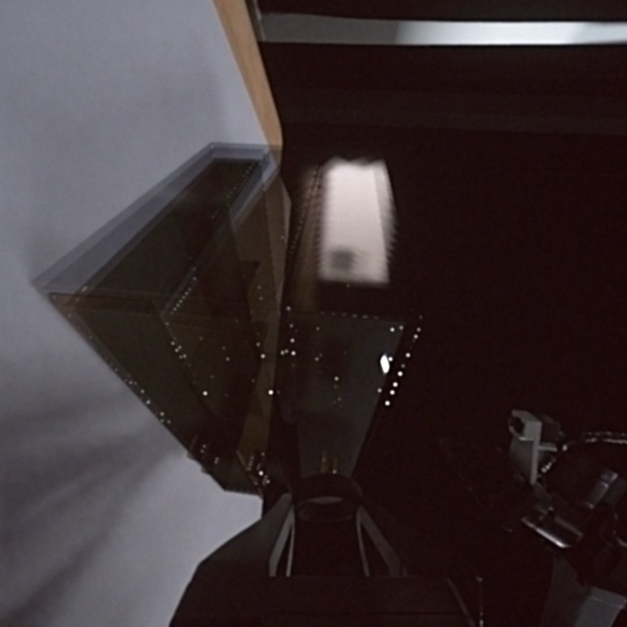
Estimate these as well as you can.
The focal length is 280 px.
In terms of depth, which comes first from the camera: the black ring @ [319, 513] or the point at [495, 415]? The black ring @ [319, 513]
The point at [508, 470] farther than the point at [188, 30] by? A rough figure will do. About 9 inches
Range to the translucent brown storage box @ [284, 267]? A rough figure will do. About 3 inches
